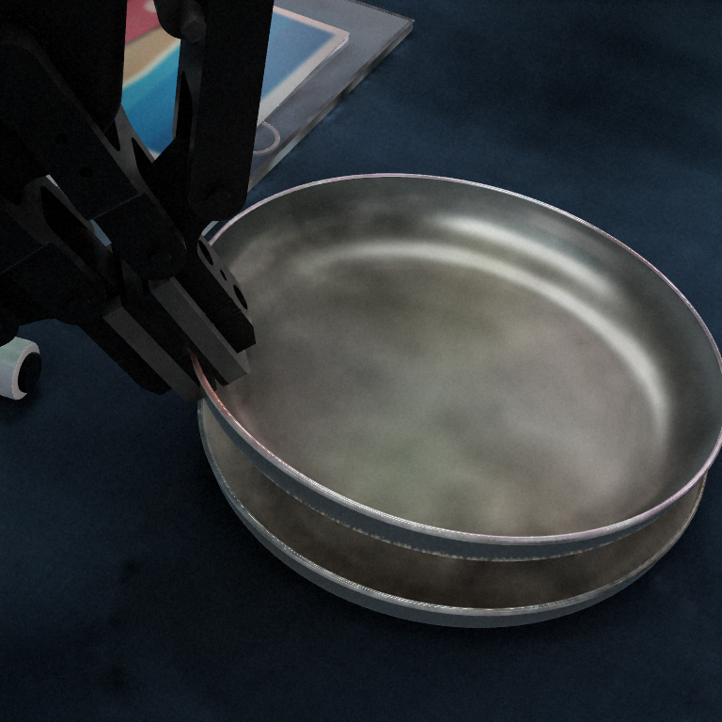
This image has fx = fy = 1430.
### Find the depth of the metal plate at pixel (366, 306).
0.379 m

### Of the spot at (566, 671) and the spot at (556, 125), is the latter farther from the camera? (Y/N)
Y

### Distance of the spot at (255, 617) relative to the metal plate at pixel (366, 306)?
0.087 m

